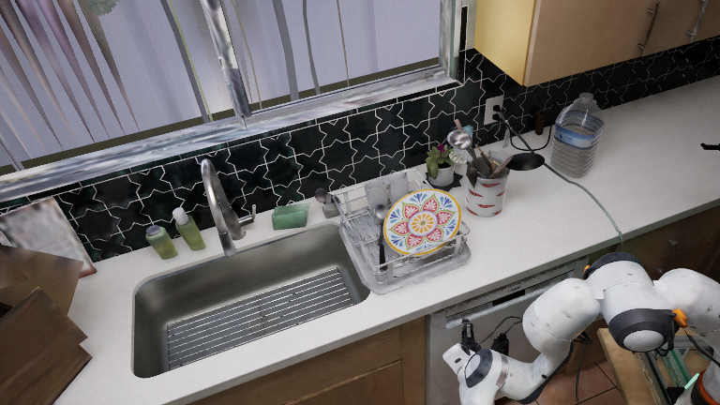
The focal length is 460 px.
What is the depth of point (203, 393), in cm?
124.3
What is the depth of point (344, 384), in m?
1.492
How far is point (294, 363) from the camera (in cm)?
130.4
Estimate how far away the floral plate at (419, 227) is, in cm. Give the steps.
Actual size ≈ 26.1 cm
Edge pixels: (383, 233), (459, 204)
Size in pixels = √((459 − 383)² + (233 − 204)²) = 81 px
Depth = focal length × actual size / size in pixels = 460 × 26.1 / 81 = 148.2 cm
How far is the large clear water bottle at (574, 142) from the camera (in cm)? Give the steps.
Actual size ≈ 27.4 cm
Edge pixels: (565, 174), (585, 104)
Size in pixels = √((585 − 565)² + (174 − 104)²) = 73 px
Depth = focal length × actual size / size in pixels = 460 × 27.4 / 73 = 172.7 cm
